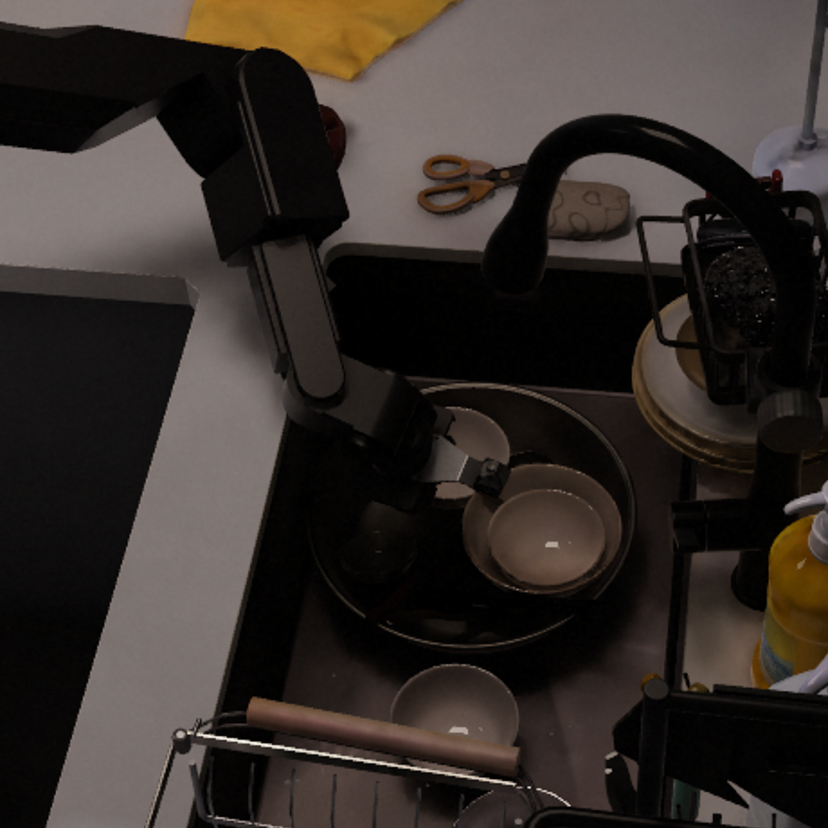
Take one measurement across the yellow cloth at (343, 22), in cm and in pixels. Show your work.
True span: about 26.1 cm
Edge pixels: (189, 16), (428, 26)
Span in the image = sqrt((428 - 189)^2 + (26 - 16)^2) = 239 px
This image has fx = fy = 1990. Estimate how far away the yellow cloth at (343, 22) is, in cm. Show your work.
Distance = focal length * true span / span in the image = 1990 * 26.1 / 239 = 217.3 cm
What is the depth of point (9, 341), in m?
2.089
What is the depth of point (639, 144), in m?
1.347
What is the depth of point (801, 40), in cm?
205.4
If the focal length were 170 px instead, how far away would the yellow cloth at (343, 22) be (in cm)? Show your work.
Distance = focal length * true span / span in the image = 170 * 26.1 / 239 = 18.6 cm
